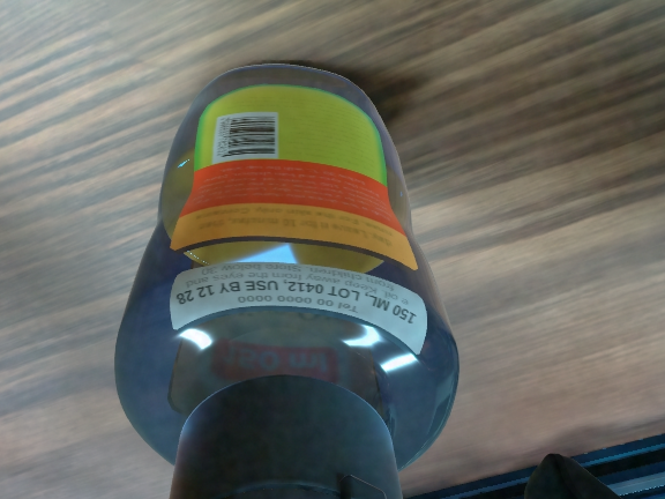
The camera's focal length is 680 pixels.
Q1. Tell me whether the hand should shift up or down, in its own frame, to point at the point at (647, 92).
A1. up

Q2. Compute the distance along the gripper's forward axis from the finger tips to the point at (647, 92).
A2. approx. 14.0 cm

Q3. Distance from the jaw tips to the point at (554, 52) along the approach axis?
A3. approx. 14.0 cm

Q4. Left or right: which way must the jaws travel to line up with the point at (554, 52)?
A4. right

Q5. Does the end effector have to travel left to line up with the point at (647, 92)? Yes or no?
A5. no

